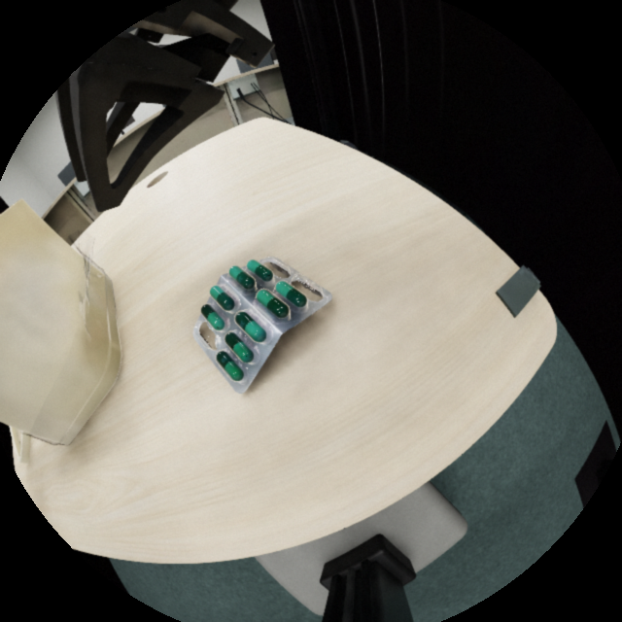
Query: Can you tell me whether the translucent container near [97, 328] or the point at [166, 259] is closer to the camera?
Result: translucent container near [97, 328]
Query: What's the camera depth reading for the green capsule blister pack near [264, 308]? I need it in inches.
Result: 4.4
Query: Let me know the depth of the point at [271, 383]. I need it in inches.
Result: 4.5
Query: Now find how far the green capsule blister pack near [264, 308] is from the translucent container near [97, 328]. I need it in inches.
Result: 5.6
